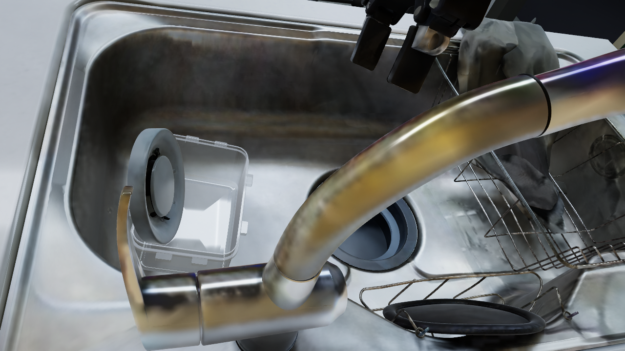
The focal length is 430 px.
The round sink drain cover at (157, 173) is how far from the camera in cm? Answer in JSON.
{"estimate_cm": 51.6}
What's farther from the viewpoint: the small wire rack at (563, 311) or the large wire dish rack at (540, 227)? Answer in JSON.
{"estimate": "large wire dish rack"}
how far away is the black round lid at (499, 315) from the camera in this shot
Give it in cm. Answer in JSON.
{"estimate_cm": 44.9}
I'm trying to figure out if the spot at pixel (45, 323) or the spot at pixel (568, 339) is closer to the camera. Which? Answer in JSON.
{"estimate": "spot at pixel (45, 323)"}
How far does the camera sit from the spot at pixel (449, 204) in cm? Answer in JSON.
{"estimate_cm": 75.9}
